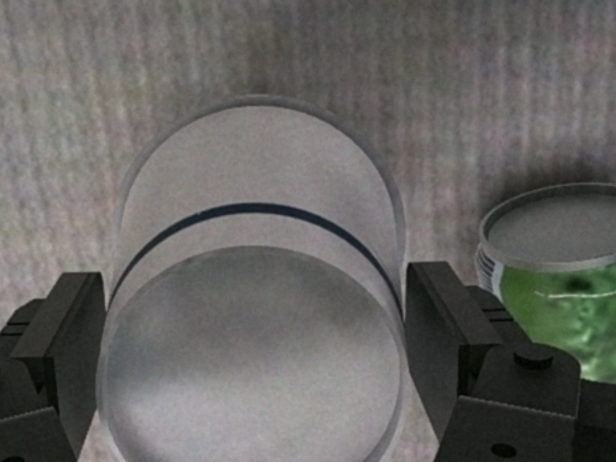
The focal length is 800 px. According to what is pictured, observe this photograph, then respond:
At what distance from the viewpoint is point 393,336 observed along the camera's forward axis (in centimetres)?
12.6

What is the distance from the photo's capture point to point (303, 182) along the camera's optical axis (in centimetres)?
14.9

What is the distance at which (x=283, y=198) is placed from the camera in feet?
0.456

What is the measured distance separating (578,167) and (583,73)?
32 millimetres

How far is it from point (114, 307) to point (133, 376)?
0.040 ft

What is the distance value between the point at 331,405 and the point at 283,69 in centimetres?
14.2

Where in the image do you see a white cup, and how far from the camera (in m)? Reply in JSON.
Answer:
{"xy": [312, 248], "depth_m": 0.124}

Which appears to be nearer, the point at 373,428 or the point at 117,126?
the point at 373,428

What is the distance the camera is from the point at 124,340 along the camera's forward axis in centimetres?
12.9

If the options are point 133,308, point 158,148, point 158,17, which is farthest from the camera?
point 158,17

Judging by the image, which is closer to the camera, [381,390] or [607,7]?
[381,390]

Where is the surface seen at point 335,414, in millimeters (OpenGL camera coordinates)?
(4, -30, -136)

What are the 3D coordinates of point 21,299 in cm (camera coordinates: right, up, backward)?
(-10.1, -2.4, -27.8)

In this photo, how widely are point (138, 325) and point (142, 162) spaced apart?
75 mm

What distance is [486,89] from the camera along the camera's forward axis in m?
0.260

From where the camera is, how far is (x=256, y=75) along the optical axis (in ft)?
0.827

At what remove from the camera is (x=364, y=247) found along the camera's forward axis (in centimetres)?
13.9

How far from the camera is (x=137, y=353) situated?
0.130 m
